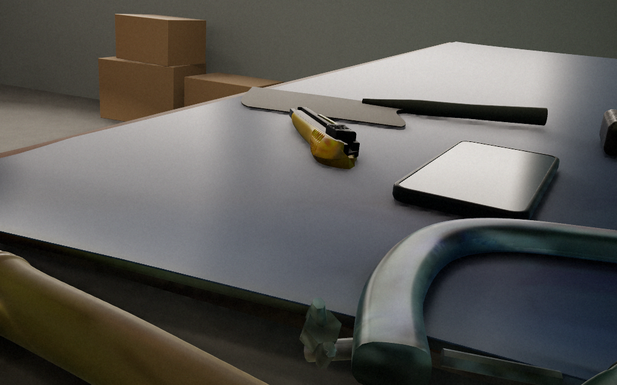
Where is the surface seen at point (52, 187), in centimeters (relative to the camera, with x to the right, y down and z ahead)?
(-13.4, -0.2, 30.9)

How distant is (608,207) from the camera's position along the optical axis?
14.33 inches

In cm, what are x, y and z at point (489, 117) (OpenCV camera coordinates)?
(18.2, -7.6, 59.3)

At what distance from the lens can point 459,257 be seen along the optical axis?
265mm

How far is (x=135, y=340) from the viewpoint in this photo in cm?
17.1

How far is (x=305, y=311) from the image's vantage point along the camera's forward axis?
0.203 m

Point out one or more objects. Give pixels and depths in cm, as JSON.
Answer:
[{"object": "phone", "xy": [482, 170], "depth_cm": 38.7}, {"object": "cleaver", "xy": [270, 97], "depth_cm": 62.0}, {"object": "yellow utility knife", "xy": [338, 138], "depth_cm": 41.5}]

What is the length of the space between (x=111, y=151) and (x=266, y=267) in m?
0.197

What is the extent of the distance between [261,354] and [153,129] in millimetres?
288

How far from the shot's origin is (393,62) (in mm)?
1099

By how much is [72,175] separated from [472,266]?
0.222m

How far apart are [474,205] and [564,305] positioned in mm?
94

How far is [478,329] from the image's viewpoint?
201 mm

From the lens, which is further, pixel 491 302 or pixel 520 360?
pixel 491 302

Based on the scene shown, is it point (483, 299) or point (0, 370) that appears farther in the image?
point (483, 299)

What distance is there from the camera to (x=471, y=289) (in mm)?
237

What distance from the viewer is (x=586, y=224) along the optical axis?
33.2 cm

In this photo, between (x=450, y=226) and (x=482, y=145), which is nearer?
(x=450, y=226)
